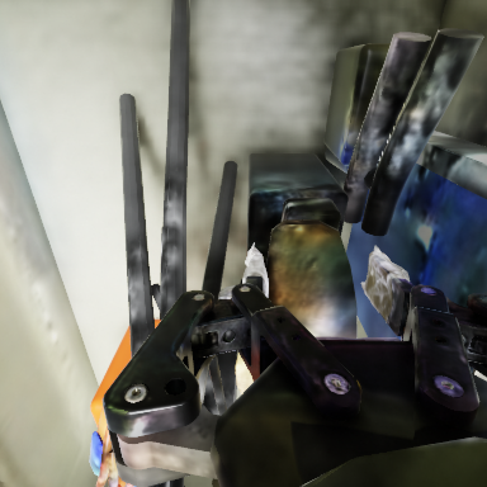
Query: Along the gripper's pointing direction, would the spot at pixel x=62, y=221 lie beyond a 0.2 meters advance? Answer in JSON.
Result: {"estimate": false}
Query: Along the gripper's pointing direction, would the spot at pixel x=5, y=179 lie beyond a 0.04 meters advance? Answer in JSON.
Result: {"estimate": true}
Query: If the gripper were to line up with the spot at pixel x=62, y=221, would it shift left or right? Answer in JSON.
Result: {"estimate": "left"}
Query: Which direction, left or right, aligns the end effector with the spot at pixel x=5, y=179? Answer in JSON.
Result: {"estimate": "left"}
